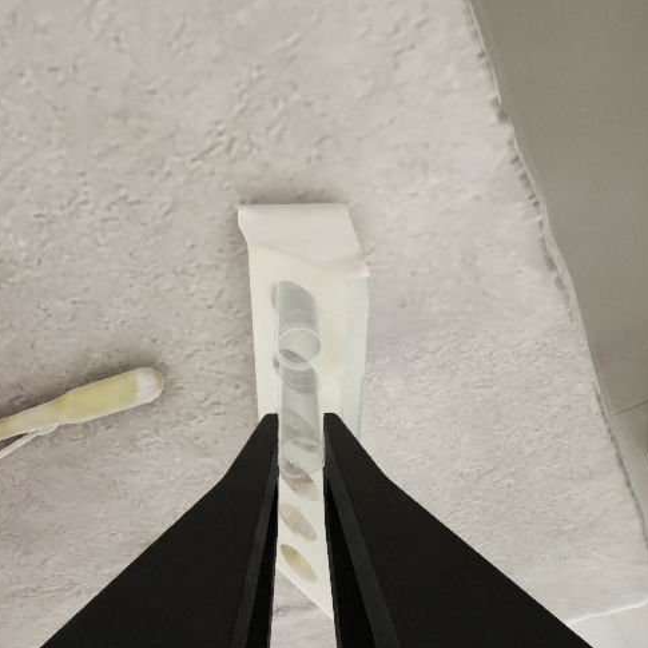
For this image, determine the depth of pixel [273, 368]. [millimeters] Answer in a sentence.
Its depth is about 145 mm.
Can you estimate how far the clear test tube at pixel [305, 352] is from the yellowish pipette at pixel [116, 398] in millimeters? Tell me briefly.
Close to 102 mm.
Which is the closer of the two, the clear test tube at pixel [305, 352] or the white stirring stick at pixel [42, 430]? Tell me briefly.
The clear test tube, I think.
By how much does the camera's distance to pixel [78, 480] exceed its distance to pixel [245, 83] in millimeters? Tell me briefly.
78 mm.
